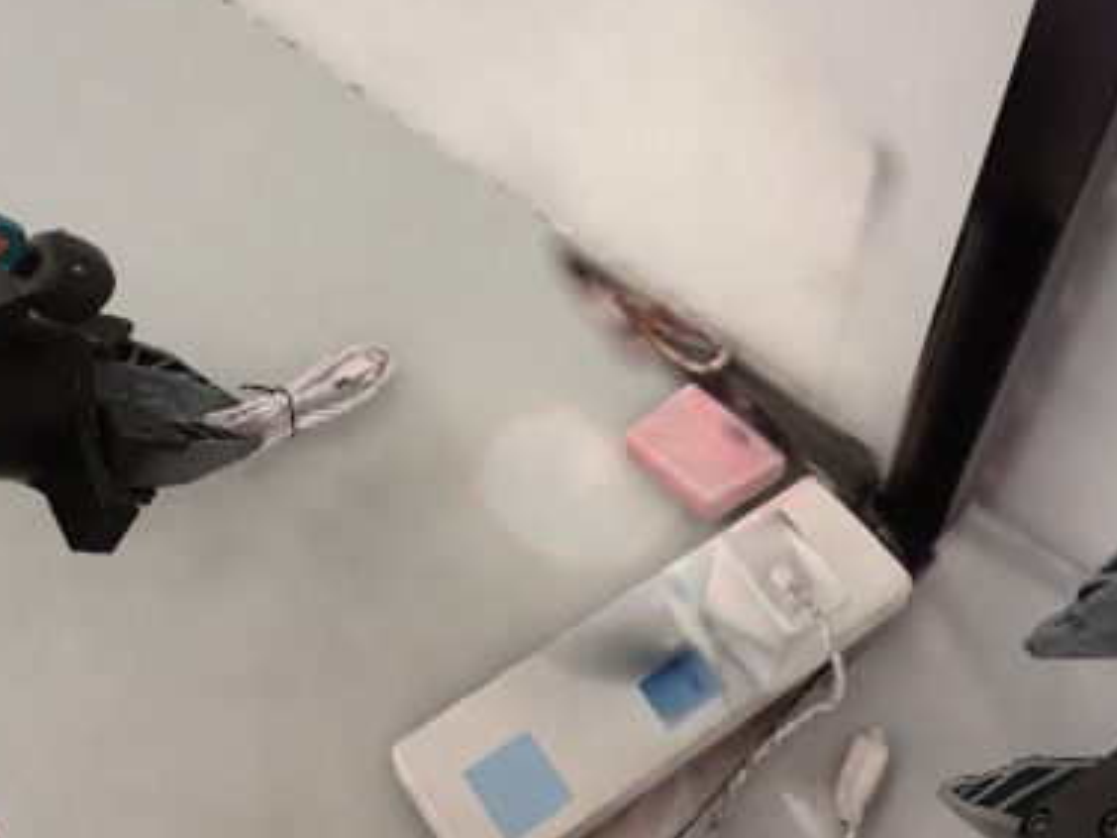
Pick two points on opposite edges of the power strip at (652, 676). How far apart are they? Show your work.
Actual span ≈ 6.7 cm
Endpoints: (606, 607), (702, 751)
Span in pixels = √((702 − 606)² + (751 − 607)²) = 173 px
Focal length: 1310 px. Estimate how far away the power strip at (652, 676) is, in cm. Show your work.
Depth = focal length × actual span ÷ span in pixels = 1310 × 6.7 ÷ 173 = 50.7 cm
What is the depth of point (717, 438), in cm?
58.7
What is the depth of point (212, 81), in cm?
78.0
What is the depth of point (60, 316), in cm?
46.8
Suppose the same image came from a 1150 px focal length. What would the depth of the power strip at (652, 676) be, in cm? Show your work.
Depth = focal length × actual span ÷ span in pixels = 1150 × 6.7 ÷ 173 = 44.5 cm
